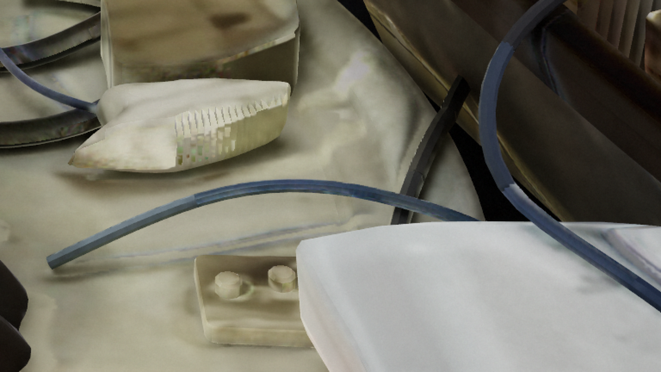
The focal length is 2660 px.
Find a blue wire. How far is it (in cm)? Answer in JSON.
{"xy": [178, 205], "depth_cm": 66.4}
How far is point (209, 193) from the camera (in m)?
0.666
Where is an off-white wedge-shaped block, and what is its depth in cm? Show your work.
Location: (130, 117)
Endpoints: (99, 129), (286, 121)
Size in the image = √((286 - 99)² + (129 - 121)²) = 187 px
Real size ≈ 5.1 cm
Depth = focal length × real size / size in the image = 2660 × 5.1 / 187 = 72.5 cm
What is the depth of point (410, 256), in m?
0.583
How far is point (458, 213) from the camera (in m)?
0.670
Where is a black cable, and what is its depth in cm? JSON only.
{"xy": [11, 138], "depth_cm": 70.5}
